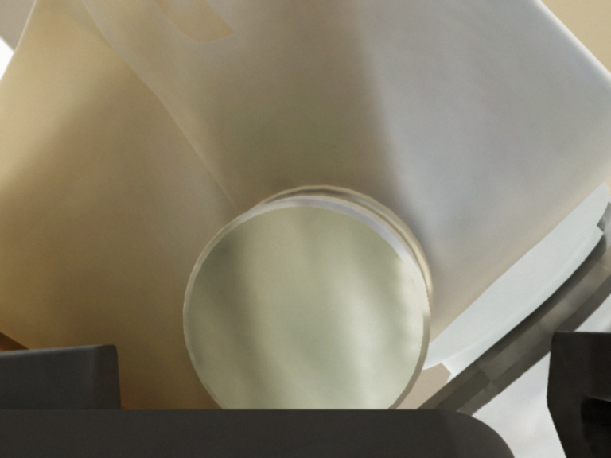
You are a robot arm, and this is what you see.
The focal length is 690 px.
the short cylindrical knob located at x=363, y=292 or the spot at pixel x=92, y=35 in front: The short cylindrical knob located at x=363, y=292
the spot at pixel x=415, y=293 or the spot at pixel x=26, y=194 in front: The spot at pixel x=415, y=293
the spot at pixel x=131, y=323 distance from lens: 0.167 meters
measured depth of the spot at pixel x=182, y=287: 0.166 meters
